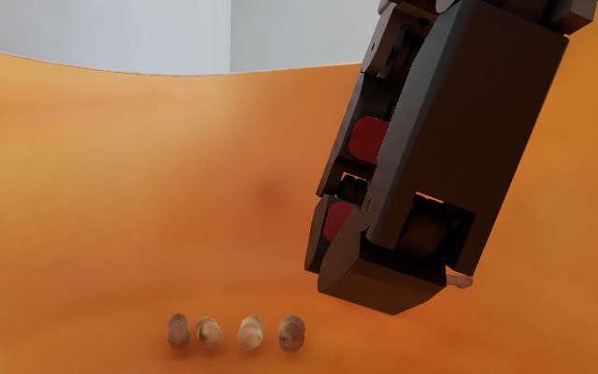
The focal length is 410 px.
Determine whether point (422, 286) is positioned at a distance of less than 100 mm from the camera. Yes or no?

no

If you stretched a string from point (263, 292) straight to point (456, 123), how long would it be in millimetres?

roughly 217 mm

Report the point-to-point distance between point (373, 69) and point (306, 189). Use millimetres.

The distance is about 131 mm.

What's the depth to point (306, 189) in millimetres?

Its depth is about 363 mm.

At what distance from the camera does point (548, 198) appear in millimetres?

It's about 256 mm away.

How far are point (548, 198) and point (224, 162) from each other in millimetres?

249 mm or so.

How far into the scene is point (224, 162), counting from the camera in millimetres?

Approximately 369 mm.

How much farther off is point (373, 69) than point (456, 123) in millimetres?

Estimated 125 mm.

